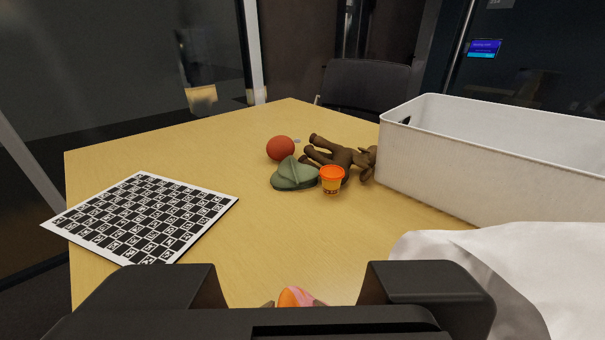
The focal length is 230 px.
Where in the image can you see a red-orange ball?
(279, 152)

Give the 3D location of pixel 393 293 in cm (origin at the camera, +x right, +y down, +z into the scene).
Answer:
(1.6, 2.2, 4.0)

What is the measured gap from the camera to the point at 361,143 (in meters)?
0.756

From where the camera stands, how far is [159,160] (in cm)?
67.4

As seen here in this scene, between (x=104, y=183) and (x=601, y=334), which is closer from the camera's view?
(x=601, y=334)

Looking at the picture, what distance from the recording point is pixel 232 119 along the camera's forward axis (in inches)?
37.85

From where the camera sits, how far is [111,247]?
0.404 metres

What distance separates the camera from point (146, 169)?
63.5 cm

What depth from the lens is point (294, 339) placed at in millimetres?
34

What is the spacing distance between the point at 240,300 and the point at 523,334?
318 millimetres

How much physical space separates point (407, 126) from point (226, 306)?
0.463 m

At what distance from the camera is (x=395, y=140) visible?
480 mm

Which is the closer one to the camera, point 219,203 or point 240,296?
point 240,296

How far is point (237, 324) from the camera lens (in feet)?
0.111

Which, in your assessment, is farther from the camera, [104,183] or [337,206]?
[104,183]

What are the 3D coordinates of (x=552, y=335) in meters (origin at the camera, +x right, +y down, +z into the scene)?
(0.112, 0.074, 0.104)

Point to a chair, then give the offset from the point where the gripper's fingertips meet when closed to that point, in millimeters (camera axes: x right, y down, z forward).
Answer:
(343, 87), offset (243, -563, 1199)

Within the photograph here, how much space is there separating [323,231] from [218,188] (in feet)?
0.911

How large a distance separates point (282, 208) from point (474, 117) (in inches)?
21.30
